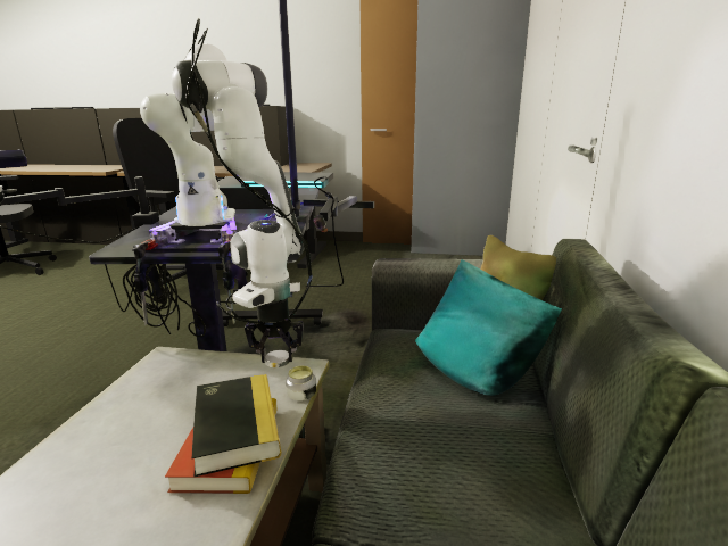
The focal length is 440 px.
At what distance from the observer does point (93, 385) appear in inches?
76.58

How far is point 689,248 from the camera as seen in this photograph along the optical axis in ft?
3.29

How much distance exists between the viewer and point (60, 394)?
1884 mm

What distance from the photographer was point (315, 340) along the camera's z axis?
2306 millimetres

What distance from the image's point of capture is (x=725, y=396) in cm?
59.2

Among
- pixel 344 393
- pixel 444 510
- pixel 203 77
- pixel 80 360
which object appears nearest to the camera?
pixel 444 510

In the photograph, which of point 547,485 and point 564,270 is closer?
point 547,485

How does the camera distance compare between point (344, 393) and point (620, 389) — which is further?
point (344, 393)

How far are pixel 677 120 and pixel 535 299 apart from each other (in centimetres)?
56.0

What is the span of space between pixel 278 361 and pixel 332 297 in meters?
1.78

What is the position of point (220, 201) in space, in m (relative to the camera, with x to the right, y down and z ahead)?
(-0.458, -0.226, 1.387)

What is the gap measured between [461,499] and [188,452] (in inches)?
21.93

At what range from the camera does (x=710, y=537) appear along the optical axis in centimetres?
53.8

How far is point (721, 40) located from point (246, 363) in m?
1.38

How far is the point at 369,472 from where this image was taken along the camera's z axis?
0.94 metres

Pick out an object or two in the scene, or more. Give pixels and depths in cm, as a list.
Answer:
- round container (297, 386): 108.2 cm
- teal pillow (495, 334): 112.7 cm
- red book (209, 485): 83.0 cm

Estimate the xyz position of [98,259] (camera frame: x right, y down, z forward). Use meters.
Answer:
(-0.777, -0.038, 1.274)

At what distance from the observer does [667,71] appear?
1.14 meters
